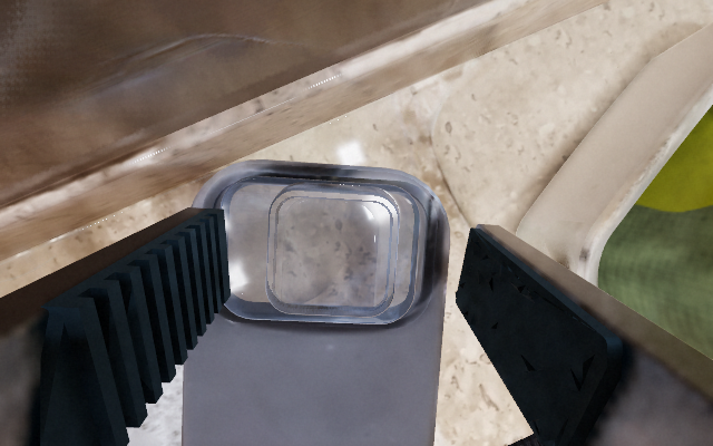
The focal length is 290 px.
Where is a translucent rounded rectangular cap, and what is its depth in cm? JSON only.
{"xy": [325, 249], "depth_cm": 8.5}
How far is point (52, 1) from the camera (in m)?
0.079
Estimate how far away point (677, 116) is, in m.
0.168
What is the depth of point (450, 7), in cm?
17.1
